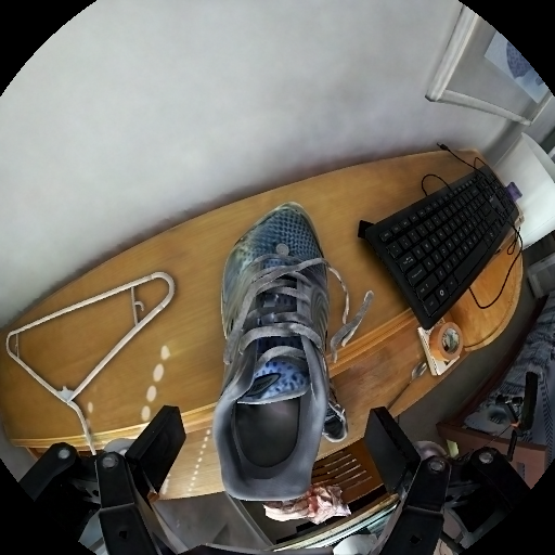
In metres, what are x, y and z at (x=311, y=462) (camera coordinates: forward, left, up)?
(0.111, -0.022, -0.118)

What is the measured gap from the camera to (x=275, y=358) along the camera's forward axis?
12.4 cm

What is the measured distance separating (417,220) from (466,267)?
0.317ft

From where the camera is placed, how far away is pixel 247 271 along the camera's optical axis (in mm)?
180

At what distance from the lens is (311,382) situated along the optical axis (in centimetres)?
11.2

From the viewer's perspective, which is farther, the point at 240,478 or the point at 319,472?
the point at 319,472

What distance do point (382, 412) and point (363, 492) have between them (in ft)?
2.31

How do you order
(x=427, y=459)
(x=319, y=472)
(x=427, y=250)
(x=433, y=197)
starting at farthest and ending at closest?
(x=319, y=472) > (x=433, y=197) > (x=427, y=250) > (x=427, y=459)

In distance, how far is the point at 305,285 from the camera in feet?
0.52

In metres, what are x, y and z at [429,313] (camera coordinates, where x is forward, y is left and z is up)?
(0.212, -0.169, -0.040)

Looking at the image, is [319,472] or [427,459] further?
[319,472]

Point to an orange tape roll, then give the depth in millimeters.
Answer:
(439, 349), 526 millimeters

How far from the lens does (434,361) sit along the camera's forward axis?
0.56 metres

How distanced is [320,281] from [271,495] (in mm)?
157

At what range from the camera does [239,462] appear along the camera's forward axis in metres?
0.12

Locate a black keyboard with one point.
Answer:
(436, 256)

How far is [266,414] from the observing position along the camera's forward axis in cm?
17.9

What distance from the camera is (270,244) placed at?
0.20m

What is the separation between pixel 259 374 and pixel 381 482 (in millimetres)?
704

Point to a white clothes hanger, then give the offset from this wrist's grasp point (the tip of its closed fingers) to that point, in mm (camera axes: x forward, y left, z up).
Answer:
(68, 397), offset (82, 274, -92)
